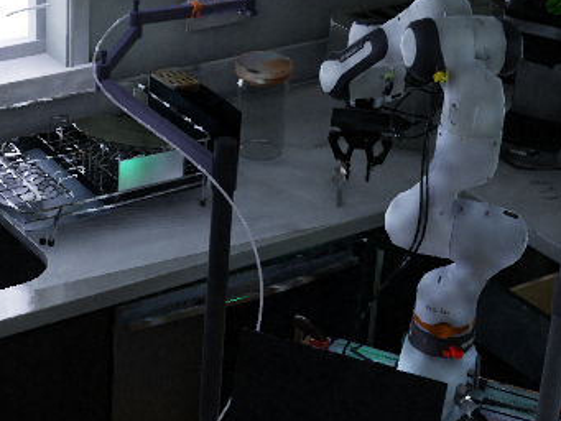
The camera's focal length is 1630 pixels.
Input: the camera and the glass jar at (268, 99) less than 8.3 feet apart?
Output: No
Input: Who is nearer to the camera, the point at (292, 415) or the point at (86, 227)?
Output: The point at (292, 415)
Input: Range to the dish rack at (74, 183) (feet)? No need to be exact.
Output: 11 feet
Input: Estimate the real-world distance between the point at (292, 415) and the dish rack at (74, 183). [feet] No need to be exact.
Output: 4 feet
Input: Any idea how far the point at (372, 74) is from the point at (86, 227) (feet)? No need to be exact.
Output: 2 feet
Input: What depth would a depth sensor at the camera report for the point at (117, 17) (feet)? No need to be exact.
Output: 12 feet
